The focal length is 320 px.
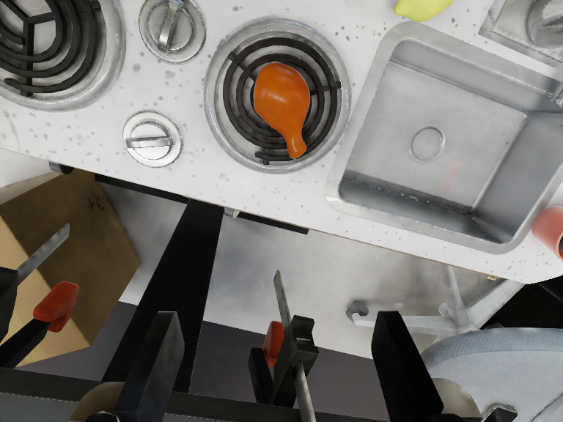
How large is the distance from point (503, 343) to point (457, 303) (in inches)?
12.96

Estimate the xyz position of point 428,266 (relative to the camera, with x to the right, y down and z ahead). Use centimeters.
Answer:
(49.6, 18.7, 106.7)

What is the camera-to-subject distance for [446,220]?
15.11 inches

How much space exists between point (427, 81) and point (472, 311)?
0.879 metres

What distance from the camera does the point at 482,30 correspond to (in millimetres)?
278

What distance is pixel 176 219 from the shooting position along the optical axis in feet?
3.033

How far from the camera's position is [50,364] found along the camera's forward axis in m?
1.088

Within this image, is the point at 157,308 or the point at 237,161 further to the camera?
the point at 157,308

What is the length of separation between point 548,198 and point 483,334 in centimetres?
39.8

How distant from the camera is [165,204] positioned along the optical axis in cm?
90.4

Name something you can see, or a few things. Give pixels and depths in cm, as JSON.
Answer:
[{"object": "orange drumstick toy", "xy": [286, 88], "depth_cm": 24.5}, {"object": "hob knob", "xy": [166, 32], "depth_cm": 24.6}, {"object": "sink", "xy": [445, 168], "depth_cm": 40.5}, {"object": "stove knob", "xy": [155, 137], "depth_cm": 28.1}]

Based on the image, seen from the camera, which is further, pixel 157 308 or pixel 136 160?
pixel 157 308

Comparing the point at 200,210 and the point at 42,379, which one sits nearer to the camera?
the point at 42,379

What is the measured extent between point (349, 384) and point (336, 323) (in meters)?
0.320

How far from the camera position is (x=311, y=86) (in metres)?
0.283

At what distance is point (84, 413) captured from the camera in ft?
0.282

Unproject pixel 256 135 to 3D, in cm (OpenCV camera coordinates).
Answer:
(-2.3, -7.1, 29.5)

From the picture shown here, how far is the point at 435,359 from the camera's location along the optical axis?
0.638 m
